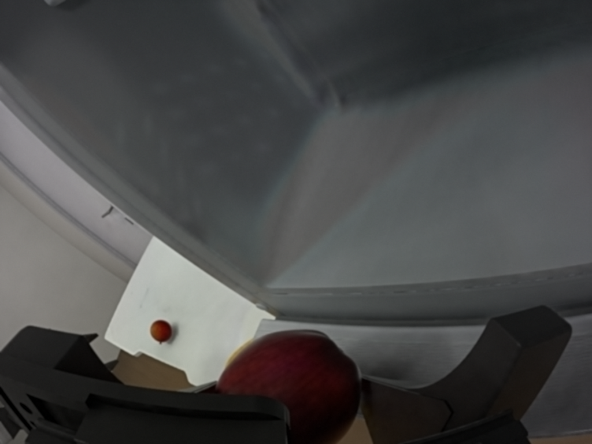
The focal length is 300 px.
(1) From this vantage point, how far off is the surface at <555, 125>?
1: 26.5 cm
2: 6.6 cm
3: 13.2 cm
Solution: 3
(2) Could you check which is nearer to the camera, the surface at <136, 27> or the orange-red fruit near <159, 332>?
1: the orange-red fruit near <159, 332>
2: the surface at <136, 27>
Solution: 2
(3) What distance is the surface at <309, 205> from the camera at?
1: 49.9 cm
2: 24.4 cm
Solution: 2
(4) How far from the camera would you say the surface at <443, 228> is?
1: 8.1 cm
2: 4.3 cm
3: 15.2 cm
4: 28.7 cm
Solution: 3
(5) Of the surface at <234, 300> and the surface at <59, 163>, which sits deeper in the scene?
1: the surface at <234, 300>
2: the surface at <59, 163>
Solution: 2
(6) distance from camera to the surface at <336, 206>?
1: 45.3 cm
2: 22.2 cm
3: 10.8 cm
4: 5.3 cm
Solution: 2
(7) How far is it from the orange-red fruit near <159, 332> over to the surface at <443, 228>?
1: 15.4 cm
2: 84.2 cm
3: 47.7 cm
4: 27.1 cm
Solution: 2
